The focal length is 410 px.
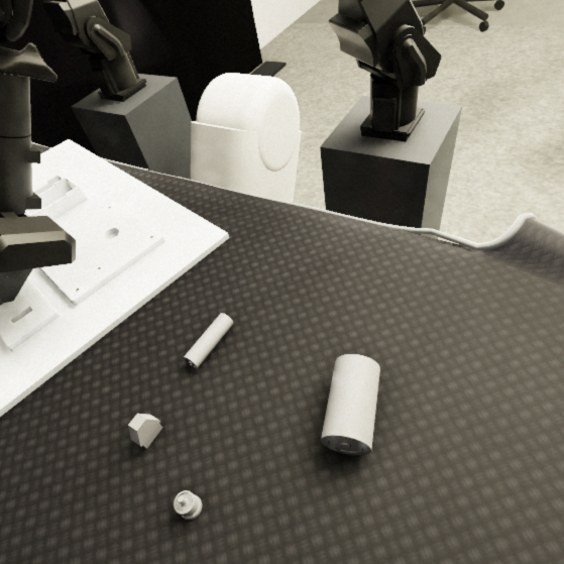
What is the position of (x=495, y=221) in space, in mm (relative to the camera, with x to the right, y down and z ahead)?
(773, -218, 1480)

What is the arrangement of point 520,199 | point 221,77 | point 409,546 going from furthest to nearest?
point 520,199, point 221,77, point 409,546

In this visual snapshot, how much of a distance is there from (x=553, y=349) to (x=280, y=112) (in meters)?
0.530

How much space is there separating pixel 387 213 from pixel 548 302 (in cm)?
26.0

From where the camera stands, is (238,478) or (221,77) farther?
(221,77)

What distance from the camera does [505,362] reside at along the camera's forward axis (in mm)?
298

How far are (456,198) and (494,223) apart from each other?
0.187m

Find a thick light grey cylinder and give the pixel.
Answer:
[340, 422]

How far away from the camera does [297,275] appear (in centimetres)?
38.6

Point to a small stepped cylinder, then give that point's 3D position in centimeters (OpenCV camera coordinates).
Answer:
(190, 509), at (-5.7, 14.1, 25.1)

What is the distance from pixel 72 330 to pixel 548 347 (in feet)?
1.302

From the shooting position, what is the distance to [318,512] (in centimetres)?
25.3

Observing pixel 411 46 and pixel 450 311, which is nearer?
pixel 450 311

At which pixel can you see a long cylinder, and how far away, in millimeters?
(221,324), 345 millimeters

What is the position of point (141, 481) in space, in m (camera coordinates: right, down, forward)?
(-0.098, 0.139, 0.282)

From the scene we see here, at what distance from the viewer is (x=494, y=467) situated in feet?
0.833

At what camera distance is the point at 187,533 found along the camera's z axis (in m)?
0.256

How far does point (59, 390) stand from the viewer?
1.121 feet

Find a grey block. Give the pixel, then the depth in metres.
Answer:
[141,427], 0.282 metres

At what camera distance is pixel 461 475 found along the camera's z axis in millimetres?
254

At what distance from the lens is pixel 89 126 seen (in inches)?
29.86
